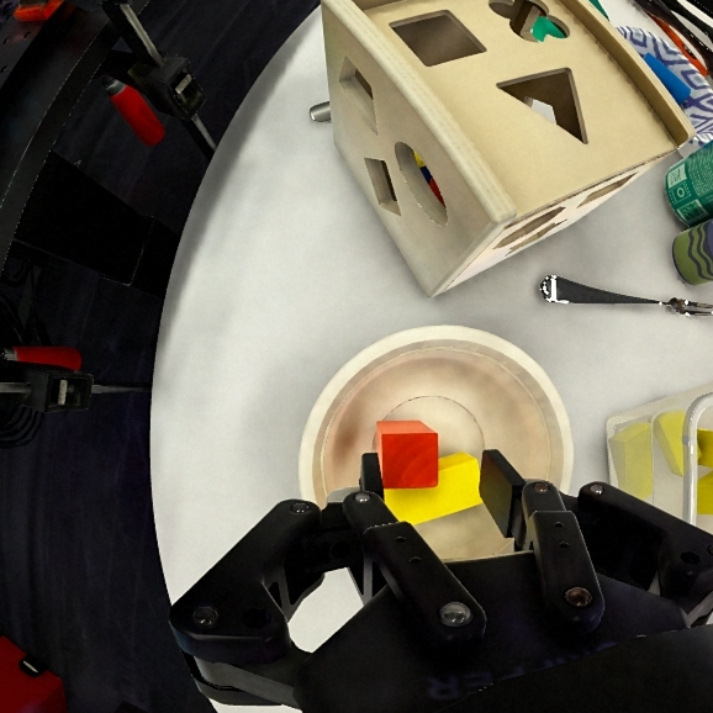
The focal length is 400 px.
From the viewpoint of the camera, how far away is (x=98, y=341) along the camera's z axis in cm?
102.7

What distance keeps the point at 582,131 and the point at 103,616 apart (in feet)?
5.284

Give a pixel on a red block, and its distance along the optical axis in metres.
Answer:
(407,453), 0.197 metres

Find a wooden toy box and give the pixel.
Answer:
(531,174)

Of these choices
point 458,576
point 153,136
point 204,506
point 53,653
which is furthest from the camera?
point 53,653

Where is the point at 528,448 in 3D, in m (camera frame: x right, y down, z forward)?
(0.109, 0.058, 0.236)

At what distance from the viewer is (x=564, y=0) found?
0.461ft

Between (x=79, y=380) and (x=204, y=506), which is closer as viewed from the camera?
(x=79, y=380)

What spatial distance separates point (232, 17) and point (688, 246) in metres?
1.616

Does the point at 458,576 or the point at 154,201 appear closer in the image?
the point at 458,576

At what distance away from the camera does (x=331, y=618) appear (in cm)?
25.8

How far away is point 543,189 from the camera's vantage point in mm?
140

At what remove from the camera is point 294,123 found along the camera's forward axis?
0.907ft

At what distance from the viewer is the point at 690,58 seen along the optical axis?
0.279 m

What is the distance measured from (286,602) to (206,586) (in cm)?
2.8

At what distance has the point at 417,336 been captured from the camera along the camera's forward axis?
0.676 feet

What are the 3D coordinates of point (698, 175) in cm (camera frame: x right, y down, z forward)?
(27.2, -14.9, 21.8)

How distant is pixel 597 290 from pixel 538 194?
167mm

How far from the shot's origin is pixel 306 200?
0.273 meters
